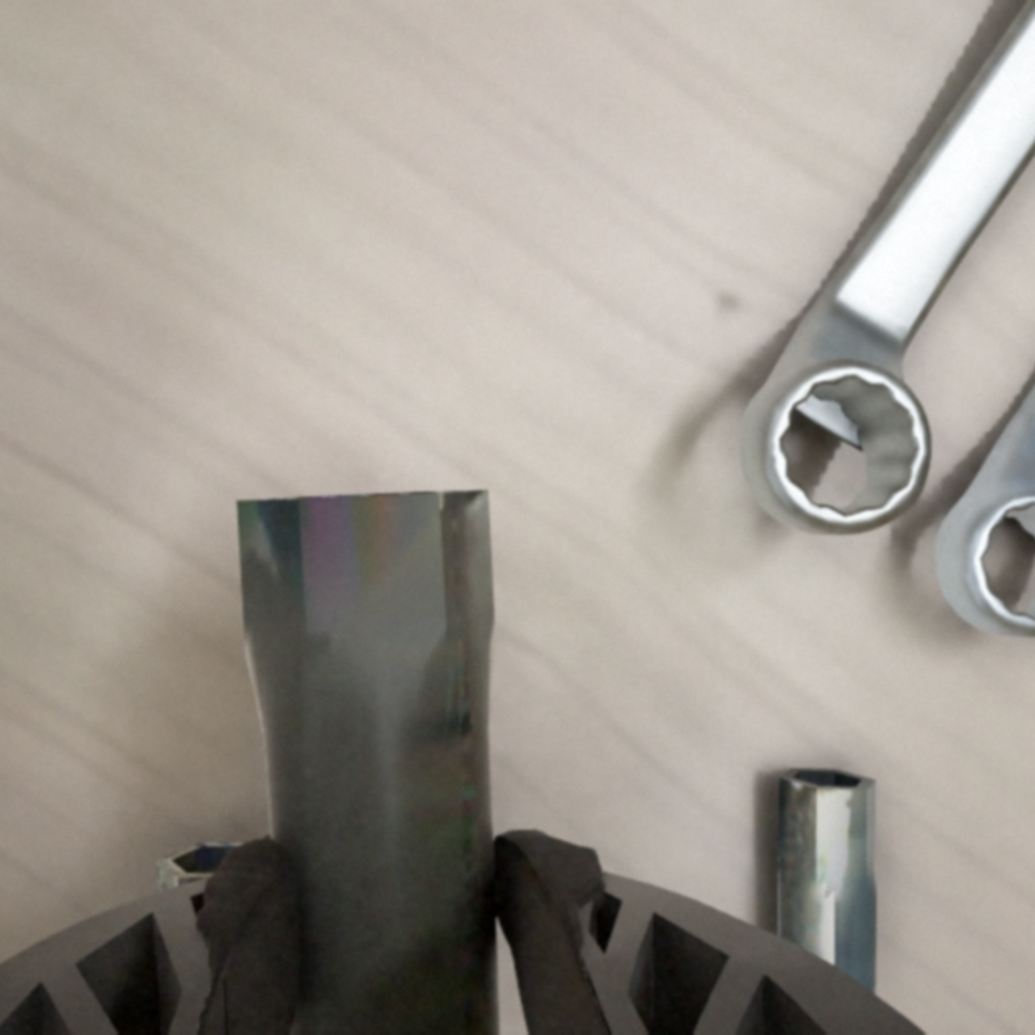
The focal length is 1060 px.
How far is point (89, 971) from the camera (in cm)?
7.8
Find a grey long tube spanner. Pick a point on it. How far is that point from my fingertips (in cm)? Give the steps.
Where the fingertips would meet: at (387, 910), depth ≈ 11.5 cm
Grey long tube spanner: at (343, 608), depth ≈ 9.6 cm
Forward = object depth - fingertip depth = 9.6 - 11.5 = -1.9 cm
Right of the fingertips ≈ -0.3 cm
Down from the fingertips ≈ -3.4 cm
Distance = √(forward² + right² + down²) = √((-1.9)² + (-0.3)² + (-3.4)²) = 3.9 cm
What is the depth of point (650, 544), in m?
0.172
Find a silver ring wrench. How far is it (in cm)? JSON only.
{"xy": [958, 164], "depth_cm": 16.3}
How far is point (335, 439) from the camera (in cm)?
17.0
